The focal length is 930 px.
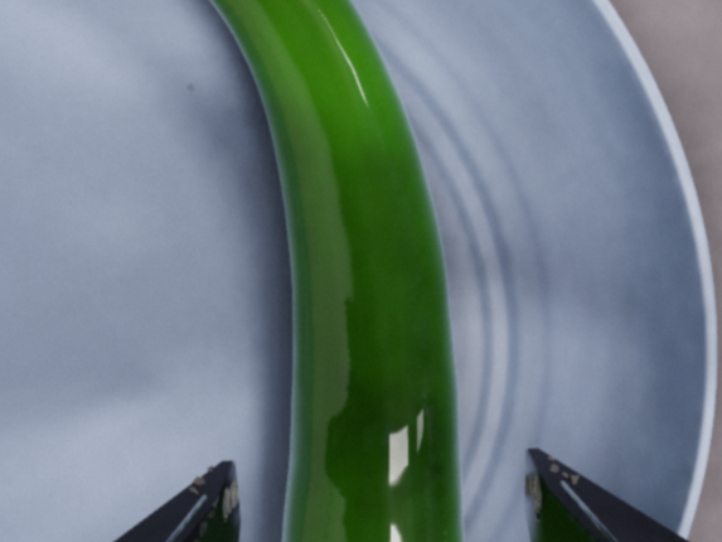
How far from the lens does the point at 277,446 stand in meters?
0.168

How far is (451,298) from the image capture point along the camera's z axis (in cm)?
16.2

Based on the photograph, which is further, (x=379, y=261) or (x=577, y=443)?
(x=577, y=443)

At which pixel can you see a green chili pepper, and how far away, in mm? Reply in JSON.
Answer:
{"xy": [372, 511], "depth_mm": 140}

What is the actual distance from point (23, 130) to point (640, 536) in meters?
0.116

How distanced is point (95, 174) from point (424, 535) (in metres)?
0.080

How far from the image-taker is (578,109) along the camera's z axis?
0.146 metres

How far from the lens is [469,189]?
6.24 inches

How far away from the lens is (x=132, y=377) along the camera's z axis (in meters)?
0.165

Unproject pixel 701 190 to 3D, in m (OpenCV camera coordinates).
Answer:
(0.060, -0.014, 0.164)

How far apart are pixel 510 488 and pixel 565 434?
0.015 metres

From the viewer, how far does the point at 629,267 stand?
0.151 m

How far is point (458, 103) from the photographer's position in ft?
0.506

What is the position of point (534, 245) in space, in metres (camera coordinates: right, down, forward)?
(0.030, -0.004, 0.159)

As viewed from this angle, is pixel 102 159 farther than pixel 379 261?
Yes

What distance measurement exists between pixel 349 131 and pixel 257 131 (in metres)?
0.028

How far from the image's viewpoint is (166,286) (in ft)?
0.531
